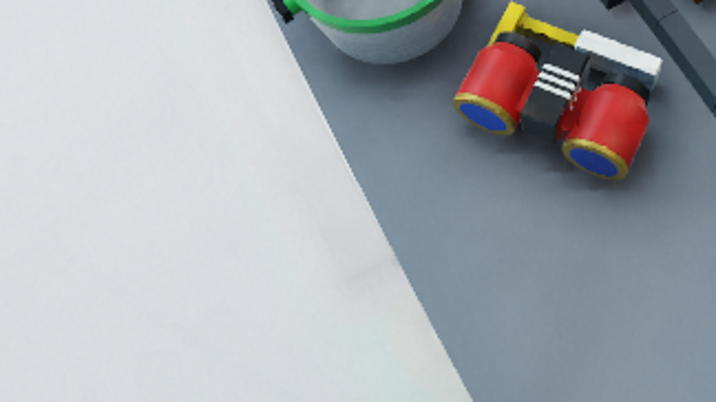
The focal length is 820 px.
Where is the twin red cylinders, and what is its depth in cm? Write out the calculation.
Location: (511, 91)
Endpoints: (477, 55), (647, 125)
Apparent size = sqrt((647 - 477)**2 + (125 - 55)**2) = 184 px
Physical size ~ 5.3 cm
Distance from the camera = focal length * physical size / apparent size = 820 * 5.3 / 184 = 23.6 cm
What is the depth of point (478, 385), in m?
0.217
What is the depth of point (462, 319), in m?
0.226
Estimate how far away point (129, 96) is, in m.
0.281
